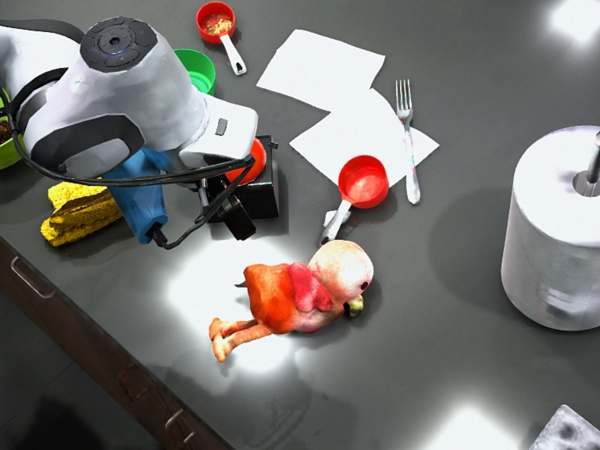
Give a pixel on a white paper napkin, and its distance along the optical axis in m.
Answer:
[331, 85], 1.494 m

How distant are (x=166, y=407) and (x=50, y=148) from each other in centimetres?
75.3

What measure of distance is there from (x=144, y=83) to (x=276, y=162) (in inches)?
20.49

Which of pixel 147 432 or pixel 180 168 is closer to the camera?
pixel 180 168

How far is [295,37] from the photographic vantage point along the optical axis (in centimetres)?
155.5

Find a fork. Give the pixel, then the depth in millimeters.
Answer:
(412, 199), 1363 millimeters

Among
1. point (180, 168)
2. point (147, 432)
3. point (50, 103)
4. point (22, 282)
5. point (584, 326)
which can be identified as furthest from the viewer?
point (147, 432)

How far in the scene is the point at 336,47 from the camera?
60.44 inches

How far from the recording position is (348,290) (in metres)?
1.242

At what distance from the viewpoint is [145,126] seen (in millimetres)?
953

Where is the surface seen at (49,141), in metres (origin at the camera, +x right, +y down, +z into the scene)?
(-0.240, -0.080, 0.922)

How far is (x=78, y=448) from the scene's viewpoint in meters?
2.192

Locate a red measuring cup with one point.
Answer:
(372, 189)

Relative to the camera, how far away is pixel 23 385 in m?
2.291

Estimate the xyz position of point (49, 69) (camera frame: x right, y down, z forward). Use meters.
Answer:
(-0.248, -0.154, 0.953)

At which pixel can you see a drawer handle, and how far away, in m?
(16, 258), 1.503 m

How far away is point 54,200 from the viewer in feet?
4.617

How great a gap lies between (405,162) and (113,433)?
114.1 cm

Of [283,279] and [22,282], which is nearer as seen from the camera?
[283,279]

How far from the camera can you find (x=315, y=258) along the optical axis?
1.256 m

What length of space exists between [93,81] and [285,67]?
657mm
